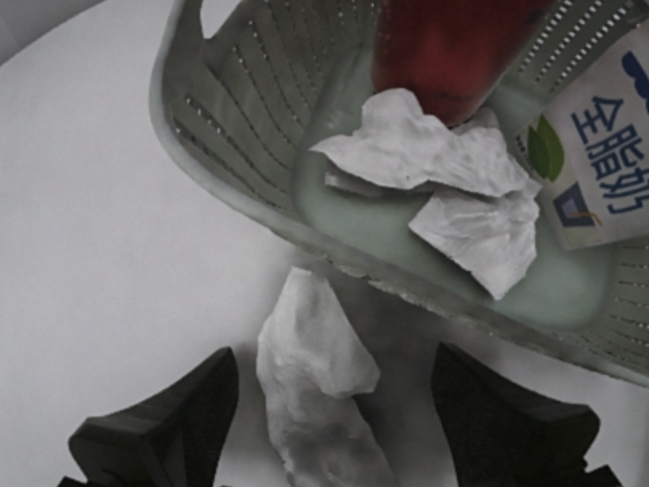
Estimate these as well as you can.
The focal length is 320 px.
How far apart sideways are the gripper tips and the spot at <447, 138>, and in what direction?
Estimate: 4.2 centimeters to the right.
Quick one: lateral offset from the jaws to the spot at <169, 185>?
8.1 centimeters to the left to line up with the spot at <169, 185>.
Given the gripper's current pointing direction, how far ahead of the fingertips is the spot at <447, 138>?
1.4 centimeters ahead.
